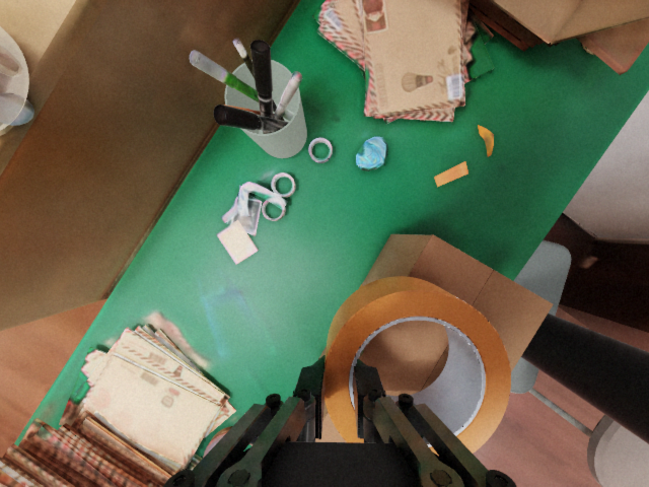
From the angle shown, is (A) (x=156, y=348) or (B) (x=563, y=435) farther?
(B) (x=563, y=435)

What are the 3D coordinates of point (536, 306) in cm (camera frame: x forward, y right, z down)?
(19.1, 18.5, 5.4)

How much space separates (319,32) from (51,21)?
27.8cm

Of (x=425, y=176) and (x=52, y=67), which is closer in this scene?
(x=52, y=67)

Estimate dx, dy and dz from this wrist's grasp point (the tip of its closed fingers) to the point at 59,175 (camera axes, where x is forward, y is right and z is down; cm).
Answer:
(6.4, -25.3, -14.6)

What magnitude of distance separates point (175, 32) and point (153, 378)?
43.7 centimetres

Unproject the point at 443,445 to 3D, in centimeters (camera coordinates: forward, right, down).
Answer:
(7.0, 3.7, 6.2)

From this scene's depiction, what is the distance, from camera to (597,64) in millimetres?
319

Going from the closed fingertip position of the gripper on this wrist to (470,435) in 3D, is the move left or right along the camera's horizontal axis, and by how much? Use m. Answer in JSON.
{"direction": "right", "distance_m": 0.075}

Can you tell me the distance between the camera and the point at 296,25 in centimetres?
34.5

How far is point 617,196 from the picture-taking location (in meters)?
0.758

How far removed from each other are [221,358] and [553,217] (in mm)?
549

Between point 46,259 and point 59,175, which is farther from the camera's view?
point 46,259

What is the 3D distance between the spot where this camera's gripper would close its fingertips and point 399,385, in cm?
7.5

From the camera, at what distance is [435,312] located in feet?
0.434

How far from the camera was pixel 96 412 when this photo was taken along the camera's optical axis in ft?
1.196

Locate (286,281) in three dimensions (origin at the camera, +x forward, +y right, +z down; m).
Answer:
(0.364, -0.054, 0.057)

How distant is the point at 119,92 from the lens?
0.234m

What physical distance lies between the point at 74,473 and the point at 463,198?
0.641 metres

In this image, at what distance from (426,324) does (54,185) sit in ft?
1.184

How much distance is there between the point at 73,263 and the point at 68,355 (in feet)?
4.334

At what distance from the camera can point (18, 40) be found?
180mm

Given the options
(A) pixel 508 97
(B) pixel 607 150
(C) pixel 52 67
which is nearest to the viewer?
(C) pixel 52 67

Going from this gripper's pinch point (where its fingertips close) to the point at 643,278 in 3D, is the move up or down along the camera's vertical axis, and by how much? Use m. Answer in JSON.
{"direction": "down", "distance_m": 0.043}

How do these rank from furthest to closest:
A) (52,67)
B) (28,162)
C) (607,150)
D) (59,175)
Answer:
(607,150), (59,175), (28,162), (52,67)

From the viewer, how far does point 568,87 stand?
0.323 m

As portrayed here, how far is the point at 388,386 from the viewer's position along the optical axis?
203mm
